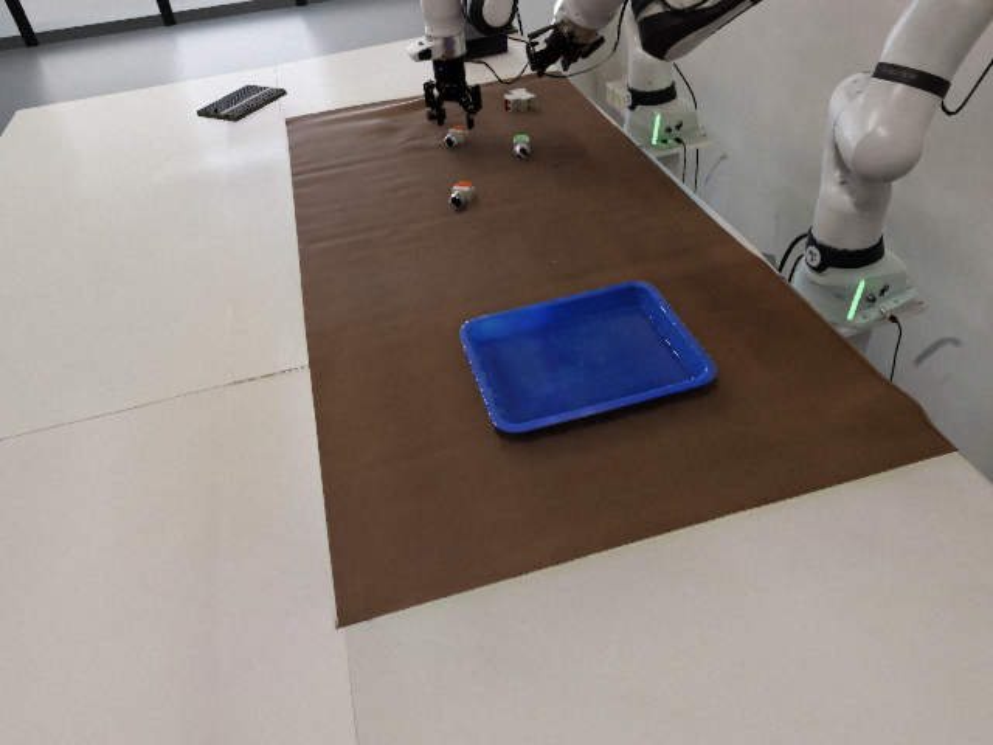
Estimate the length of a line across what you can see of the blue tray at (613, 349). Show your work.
Actual size ~ 33.4 cm
Edges: (476, 380), (687, 328)
Apparent size = sqrt((687 - 476)**2 + (380 - 328)**2) = 217 px
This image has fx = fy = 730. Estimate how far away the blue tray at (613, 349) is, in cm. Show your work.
Depth = focal length * actual size / apparent size = 730 * 33.4 / 217 = 112.4 cm
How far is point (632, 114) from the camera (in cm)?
189.8
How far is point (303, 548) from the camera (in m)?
0.92
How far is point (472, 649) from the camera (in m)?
0.80
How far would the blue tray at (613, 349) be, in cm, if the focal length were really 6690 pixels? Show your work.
Depth = focal length * actual size / apparent size = 6690 * 33.4 / 217 = 1029.7 cm
